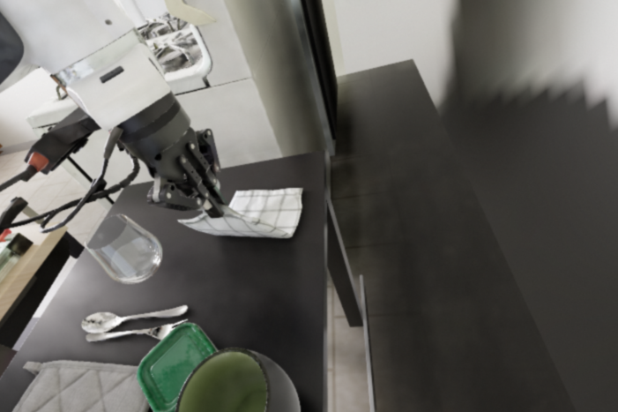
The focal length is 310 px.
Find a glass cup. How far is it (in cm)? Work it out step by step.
Location: (128, 263)
Endpoints: (99, 223), (151, 275)
Size in the image = sqrt((151 - 99)**2 + (275 - 223)**2) = 74 px
Physical size ~ 11.8 cm
Depth = focal length * physical size / size in the image = 310 * 11.8 / 74 = 49.4 cm
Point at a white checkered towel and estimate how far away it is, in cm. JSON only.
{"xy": [249, 221], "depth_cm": 42.6}
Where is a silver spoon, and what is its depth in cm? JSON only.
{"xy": [95, 323], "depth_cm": 49.2}
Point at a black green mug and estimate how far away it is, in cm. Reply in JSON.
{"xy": [230, 390], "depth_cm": 34.8}
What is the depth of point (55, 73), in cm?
26.6
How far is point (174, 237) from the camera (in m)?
0.591
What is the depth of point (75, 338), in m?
0.491
